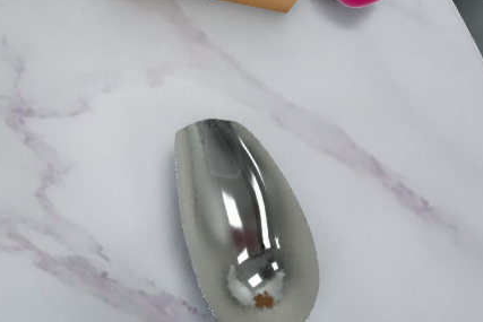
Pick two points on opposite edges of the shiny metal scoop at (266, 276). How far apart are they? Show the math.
True span ≈ 9.9 cm
Edges: (204, 298), (317, 260)
Span in the image = √((317 - 204)² + (298 - 260)²) = 119 px
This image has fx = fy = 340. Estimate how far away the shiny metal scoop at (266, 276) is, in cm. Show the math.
Depth = focal length × true span / span in the image = 340 × 9.9 / 119 = 28.3 cm
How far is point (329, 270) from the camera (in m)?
0.328
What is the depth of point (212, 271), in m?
0.288
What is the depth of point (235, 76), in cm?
31.1
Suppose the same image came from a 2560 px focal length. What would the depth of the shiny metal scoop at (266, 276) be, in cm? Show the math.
Depth = focal length × true span / span in the image = 2560 × 9.9 / 119 = 213.0 cm
